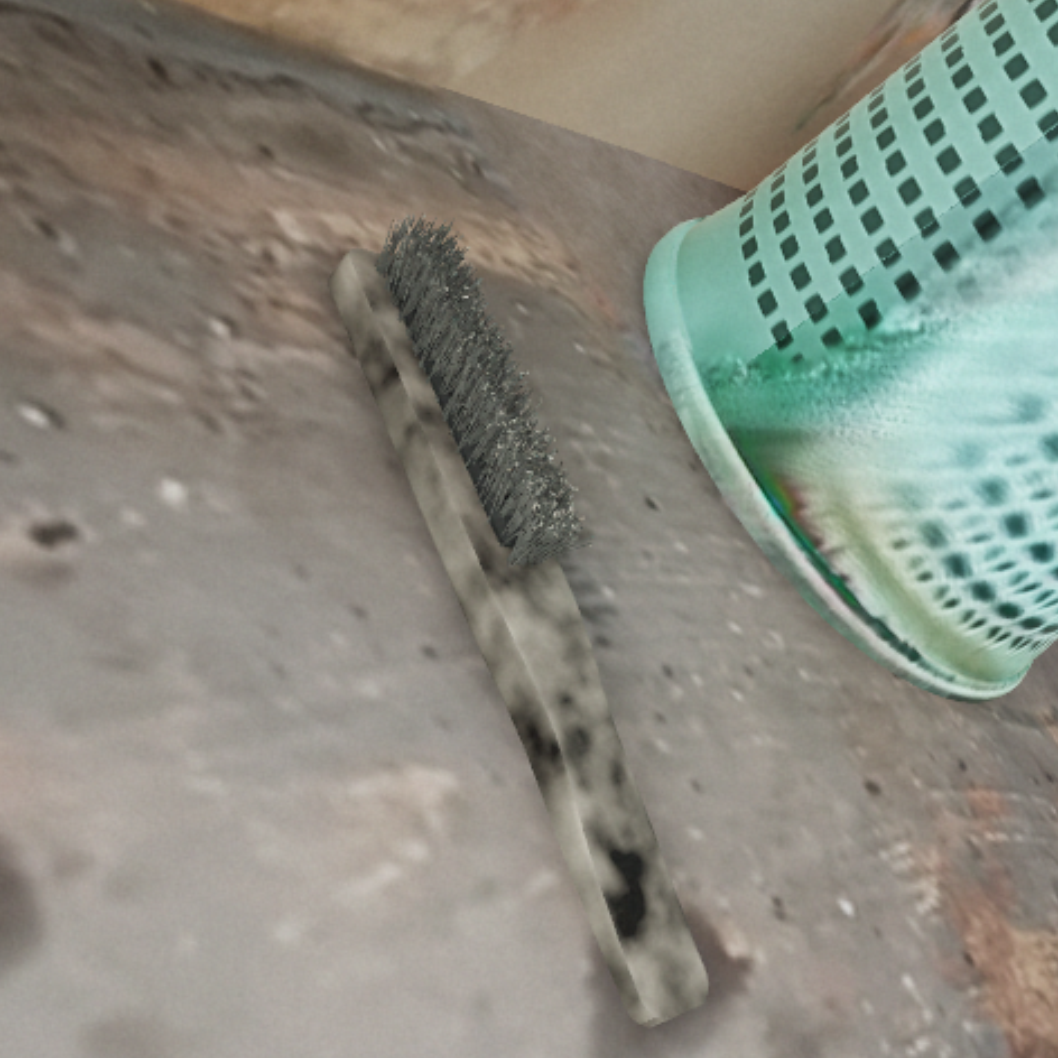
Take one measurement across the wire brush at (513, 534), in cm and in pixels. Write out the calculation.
Physical size ≈ 21.6 cm
Endpoints: (389, 231), (705, 1001)
Apparent size = √((705 - 389)² + (1001 - 231)²) = 832 px
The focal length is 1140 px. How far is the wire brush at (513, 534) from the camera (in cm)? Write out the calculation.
Distance from the camera = focal length × physical size / apparent size = 1140 × 21.6 / 832 = 29.6 cm
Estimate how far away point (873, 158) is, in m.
0.394
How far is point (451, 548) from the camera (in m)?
0.289
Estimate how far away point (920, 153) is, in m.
0.379
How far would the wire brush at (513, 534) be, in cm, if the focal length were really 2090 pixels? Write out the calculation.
Distance from the camera = focal length × physical size / apparent size = 2090 × 21.6 / 832 = 54.3 cm
